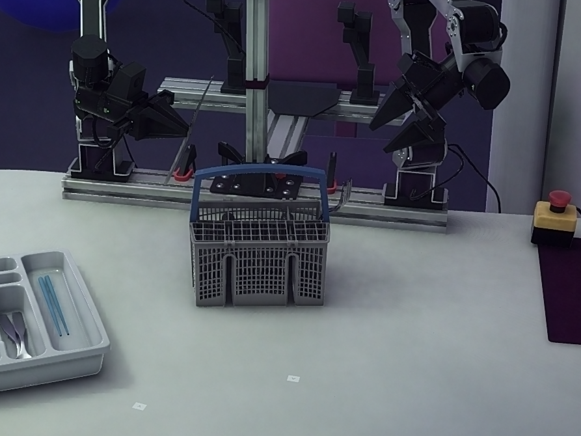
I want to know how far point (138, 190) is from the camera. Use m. around 2.41 m
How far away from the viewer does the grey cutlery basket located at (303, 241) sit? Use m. around 2.06 m
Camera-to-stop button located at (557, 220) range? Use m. around 2.29 m
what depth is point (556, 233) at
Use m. around 2.30 m
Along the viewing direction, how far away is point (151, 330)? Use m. around 2.04 m
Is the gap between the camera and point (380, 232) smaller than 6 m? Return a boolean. true
